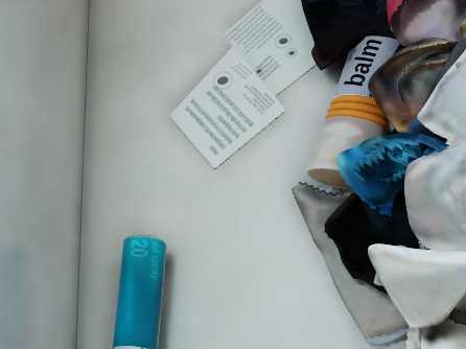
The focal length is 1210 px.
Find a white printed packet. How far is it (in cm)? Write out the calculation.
Position in the image: (217, 128)
Edge pixels: (187, 139), (260, 78)
Apparent size = √((260 - 187)² + (139 - 78)²) = 95 px
Physical size ≈ 5.4 cm
Depth = focal length × physical size / apparent size = 1210 × 5.4 / 95 = 68.8 cm
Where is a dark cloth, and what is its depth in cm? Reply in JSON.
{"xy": [352, 18], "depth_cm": 66.8}
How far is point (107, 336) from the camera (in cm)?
64.6
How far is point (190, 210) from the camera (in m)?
0.666
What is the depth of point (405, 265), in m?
0.560
